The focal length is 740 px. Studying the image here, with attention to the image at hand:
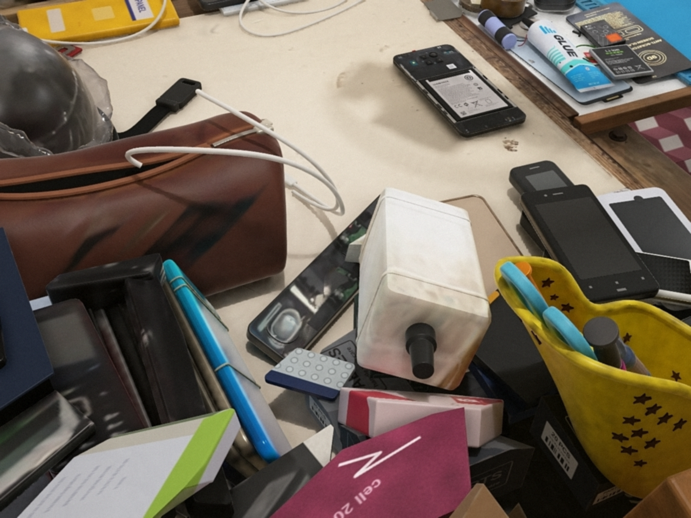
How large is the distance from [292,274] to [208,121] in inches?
5.43

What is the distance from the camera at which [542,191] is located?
62.2cm

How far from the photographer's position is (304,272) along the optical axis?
0.575 m

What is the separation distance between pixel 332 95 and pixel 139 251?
13.61 inches

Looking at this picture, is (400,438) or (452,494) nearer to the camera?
(452,494)

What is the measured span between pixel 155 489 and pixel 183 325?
6.25 inches

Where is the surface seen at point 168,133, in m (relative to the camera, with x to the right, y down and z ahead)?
(-0.134, -0.096, 0.564)

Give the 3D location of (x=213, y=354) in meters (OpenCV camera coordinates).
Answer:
(-0.080, 0.058, 0.452)

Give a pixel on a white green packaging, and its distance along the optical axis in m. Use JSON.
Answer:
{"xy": [117, 465], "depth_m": 0.348}

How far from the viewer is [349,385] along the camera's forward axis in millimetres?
490

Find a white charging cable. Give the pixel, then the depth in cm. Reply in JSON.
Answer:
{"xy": [260, 155], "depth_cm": 49.7}

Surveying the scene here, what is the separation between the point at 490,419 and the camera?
443mm

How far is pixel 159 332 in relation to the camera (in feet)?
1.442

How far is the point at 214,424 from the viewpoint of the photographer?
36.0cm

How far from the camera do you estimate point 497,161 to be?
2.338ft

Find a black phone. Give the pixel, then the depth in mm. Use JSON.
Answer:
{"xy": [473, 104], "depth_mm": 765}

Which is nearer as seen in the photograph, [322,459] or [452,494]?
[452,494]

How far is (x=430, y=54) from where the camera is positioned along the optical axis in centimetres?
83.6

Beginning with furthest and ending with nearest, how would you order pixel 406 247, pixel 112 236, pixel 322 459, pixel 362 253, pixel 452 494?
pixel 362 253 → pixel 112 236 → pixel 406 247 → pixel 322 459 → pixel 452 494

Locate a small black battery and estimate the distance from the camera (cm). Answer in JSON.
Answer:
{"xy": [634, 67], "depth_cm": 82.4}

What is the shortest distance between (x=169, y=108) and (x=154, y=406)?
1.376 feet
